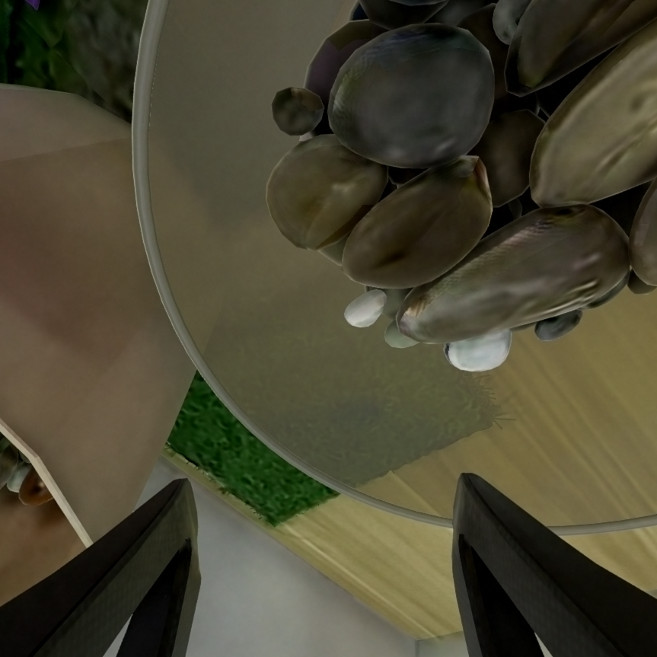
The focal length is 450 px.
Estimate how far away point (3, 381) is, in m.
0.102
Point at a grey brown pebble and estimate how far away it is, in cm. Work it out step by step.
Pixel: (483, 296)
Edge pixels: (496, 230), (526, 324)
Span in the image = sqrt((526 - 496)**2 + (324 - 230)**2) = 99 px
Actual span ~ 3.4 cm
Distance from the camera = focal length * actual span / span in the image = 450 * 3.4 / 99 = 15.5 cm
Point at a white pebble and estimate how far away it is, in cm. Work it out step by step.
Pixel: (370, 308)
Edge pixels: (347, 322), (386, 296)
Span in the image = sqrt((386 - 347)**2 + (322 - 296)**2) = 47 px
Actual span ~ 1.8 cm
Distance from the camera = focal length * actual span / span in the image = 450 * 1.8 / 47 = 17.2 cm
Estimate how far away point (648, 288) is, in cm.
16.1
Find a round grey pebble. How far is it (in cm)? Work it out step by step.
Pixel: (438, 85)
Edge pixels: (329, 95), (493, 95)
Span in the image = 493 - 329 = 164 px
Actual span ~ 4.3 cm
Distance from the camera = focal length * actual span / span in the image = 450 * 4.3 / 164 = 11.8 cm
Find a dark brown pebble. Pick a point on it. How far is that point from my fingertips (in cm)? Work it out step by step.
Where the fingertips would meet: at (322, 502), depth ~ 9.7 cm
Dark brown pebble: at (457, 217), depth ~ 12.4 cm
Forward = object depth - fingertip depth = 12.4 - 9.7 = 2.7 cm
Right of the fingertips ~ 3.7 cm
Down from the fingertips ~ -7.0 cm
Distance = sqrt(forward**2 + right**2 + down**2) = sqrt(2.7**2 + 3.7**2 + (-7.0)**2) = 8.4 cm
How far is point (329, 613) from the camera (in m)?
0.452
